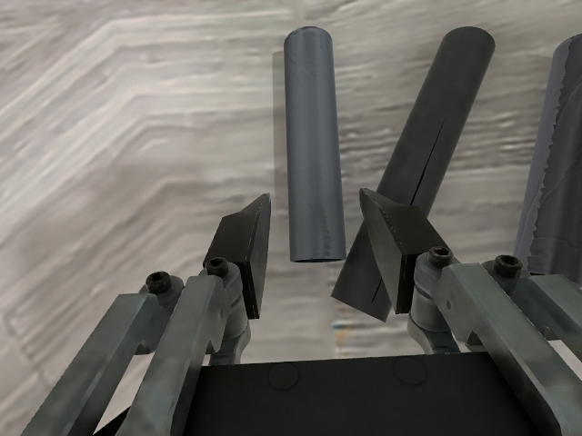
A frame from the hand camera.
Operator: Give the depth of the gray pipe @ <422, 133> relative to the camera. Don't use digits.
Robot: Sixteen centimetres
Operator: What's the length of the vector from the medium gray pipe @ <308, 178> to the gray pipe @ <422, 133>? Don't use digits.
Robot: Six centimetres
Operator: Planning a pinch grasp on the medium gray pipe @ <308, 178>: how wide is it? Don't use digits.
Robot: Three centimetres
